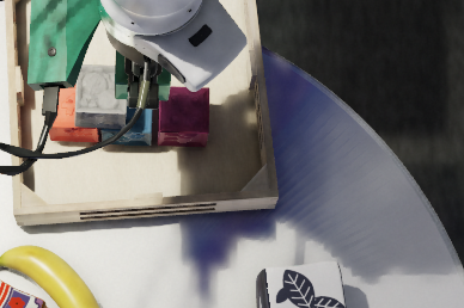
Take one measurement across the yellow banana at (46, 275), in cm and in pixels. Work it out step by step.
True span ≈ 11.2 cm
Edges: (4, 253), (97, 302)
Span in the image = √((97 - 4)² + (302 - 253)²) = 105 px
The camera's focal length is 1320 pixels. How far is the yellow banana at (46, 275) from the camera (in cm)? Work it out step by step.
Distance = focal length · true span / span in the image = 1320 · 11.2 / 105 = 140.8 cm
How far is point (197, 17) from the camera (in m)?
1.068
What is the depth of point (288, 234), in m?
1.417
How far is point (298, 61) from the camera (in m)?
2.625
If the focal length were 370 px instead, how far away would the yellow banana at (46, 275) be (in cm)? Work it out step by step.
Distance = focal length · true span / span in the image = 370 · 11.2 / 105 = 39.5 cm
